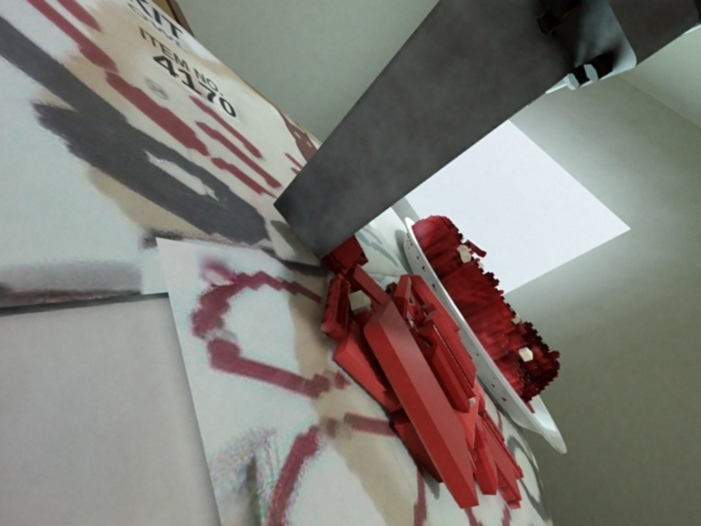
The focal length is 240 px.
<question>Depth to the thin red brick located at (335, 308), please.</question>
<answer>9.4 cm</answer>
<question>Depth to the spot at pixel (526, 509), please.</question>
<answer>14.5 cm</answer>
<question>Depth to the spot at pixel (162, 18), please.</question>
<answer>14.5 cm</answer>
